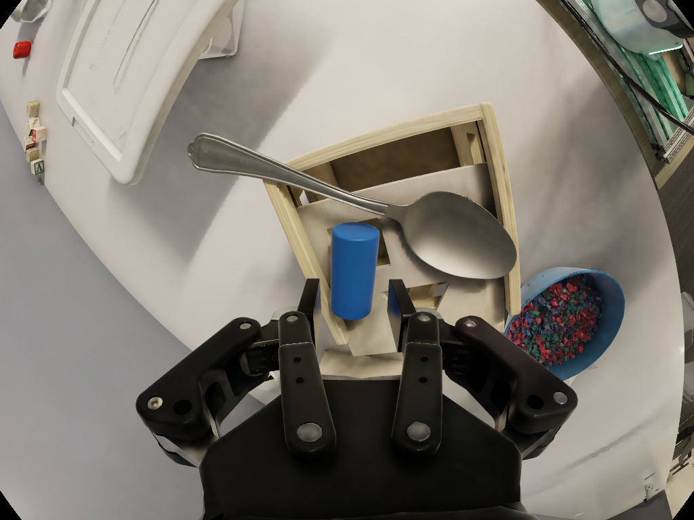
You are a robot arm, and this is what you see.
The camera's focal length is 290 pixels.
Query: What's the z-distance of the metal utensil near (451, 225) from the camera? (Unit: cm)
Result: roughly 17.0 centimeters
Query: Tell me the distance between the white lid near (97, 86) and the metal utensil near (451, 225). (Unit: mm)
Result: roughly 344 millimeters
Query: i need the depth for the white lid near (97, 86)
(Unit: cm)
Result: roughly 16.8 centimeters
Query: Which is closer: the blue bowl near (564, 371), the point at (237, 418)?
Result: the blue bowl near (564, 371)
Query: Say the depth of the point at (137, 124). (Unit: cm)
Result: roughly 17.7 centimeters
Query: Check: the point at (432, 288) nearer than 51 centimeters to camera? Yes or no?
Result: yes
